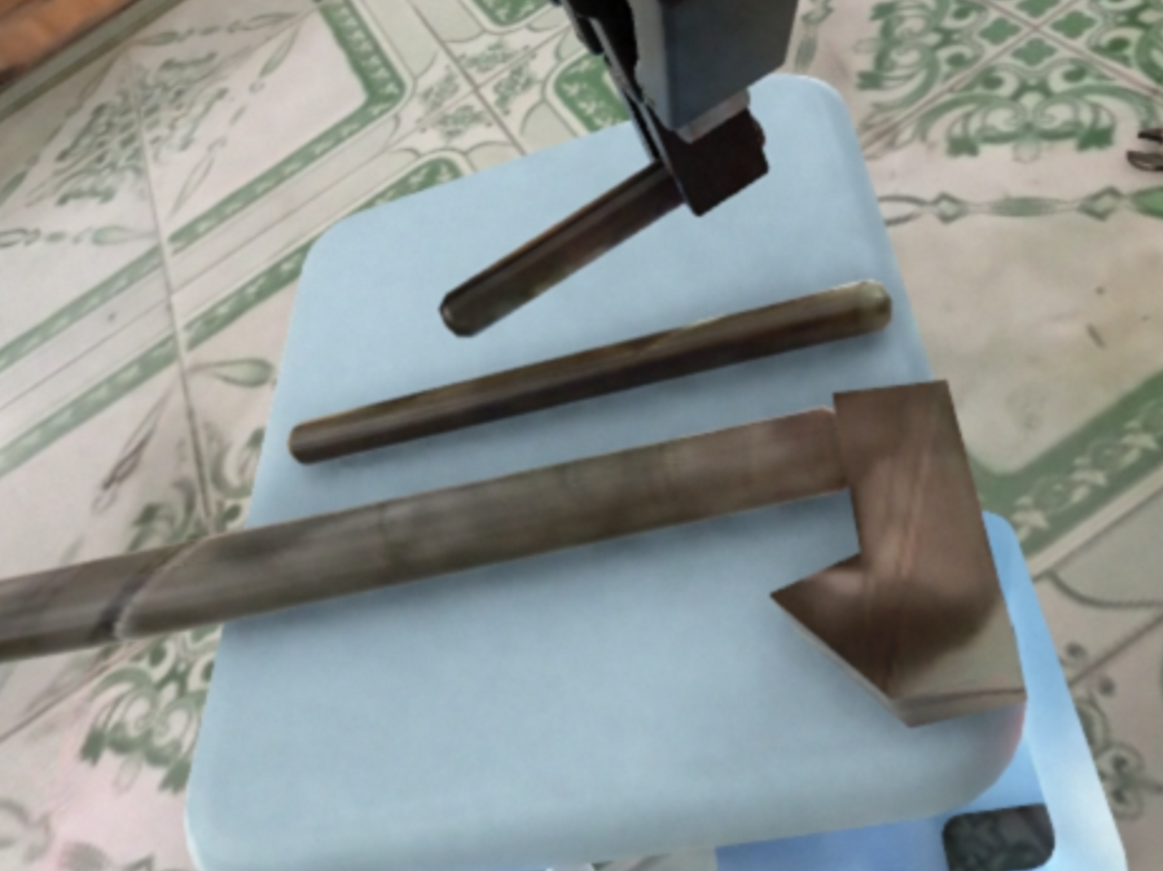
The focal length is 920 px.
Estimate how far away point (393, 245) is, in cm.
36.1
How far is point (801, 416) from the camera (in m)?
0.227
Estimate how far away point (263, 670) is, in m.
0.267
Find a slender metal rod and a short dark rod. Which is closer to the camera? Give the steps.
Slender metal rod: at (542, 388), depth ≈ 27.4 cm
Short dark rod: at (539, 268), depth ≈ 22.3 cm
Compare the depths: 22.3 < 27.4
Closer to the camera: short dark rod
